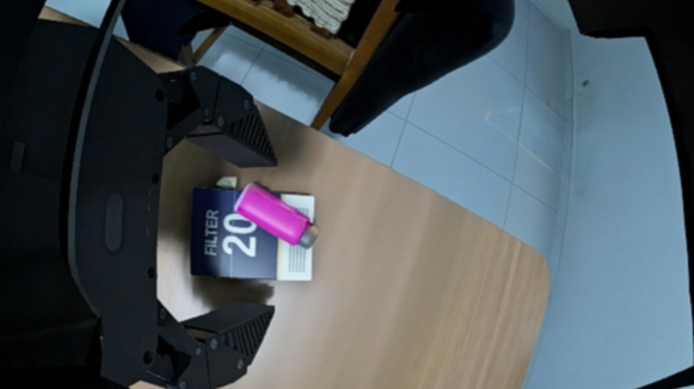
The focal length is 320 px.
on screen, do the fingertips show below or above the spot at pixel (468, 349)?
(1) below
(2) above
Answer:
2
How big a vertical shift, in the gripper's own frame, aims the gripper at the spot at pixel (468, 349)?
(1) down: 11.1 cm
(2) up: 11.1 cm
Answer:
1
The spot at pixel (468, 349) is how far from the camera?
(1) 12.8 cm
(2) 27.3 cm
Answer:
2
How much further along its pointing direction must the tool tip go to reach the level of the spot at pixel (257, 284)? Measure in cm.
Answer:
1.3 cm.
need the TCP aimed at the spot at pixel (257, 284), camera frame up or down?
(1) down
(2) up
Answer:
1
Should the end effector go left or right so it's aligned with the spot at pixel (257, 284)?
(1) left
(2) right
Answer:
1
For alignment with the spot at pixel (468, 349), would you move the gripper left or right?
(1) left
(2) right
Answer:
2
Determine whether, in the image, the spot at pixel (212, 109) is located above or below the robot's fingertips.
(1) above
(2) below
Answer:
1
